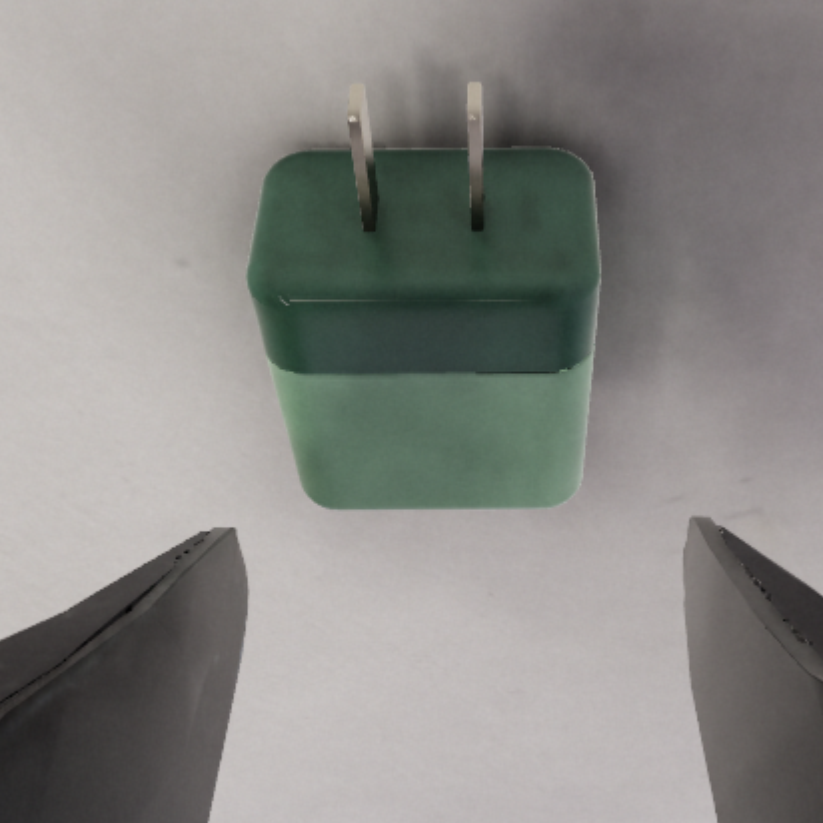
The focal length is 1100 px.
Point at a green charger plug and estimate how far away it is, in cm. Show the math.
Position in the image: (480, 394)
Endpoints: (422, 147), (426, 508)
Size in pixels = √((426 − 422)² + (508 − 147)²) = 361 px
Physical size ≈ 4.9 cm
Distance = focal length × physical size / size in pixels = 1100 × 4.9 / 361 = 14.9 cm
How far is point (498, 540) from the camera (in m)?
0.215
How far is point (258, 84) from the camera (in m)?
0.132
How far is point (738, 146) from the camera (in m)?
0.139
